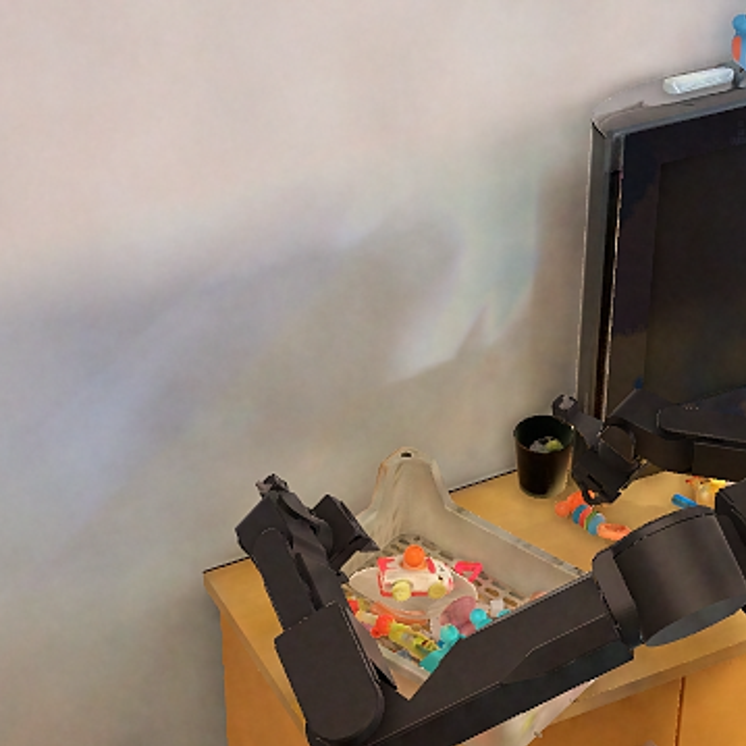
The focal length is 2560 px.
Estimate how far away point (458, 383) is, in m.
3.343
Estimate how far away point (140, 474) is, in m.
3.160
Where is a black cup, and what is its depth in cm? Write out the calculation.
Pixel: (530, 472)
Edge pixels: (543, 415), (543, 498)
Apparent span = 498 - 415 = 83 px
True span: about 11.2 cm
Depth = focal length * true span / apparent span = 2560 * 11.2 / 83 = 345.4 cm
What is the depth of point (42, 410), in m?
3.024
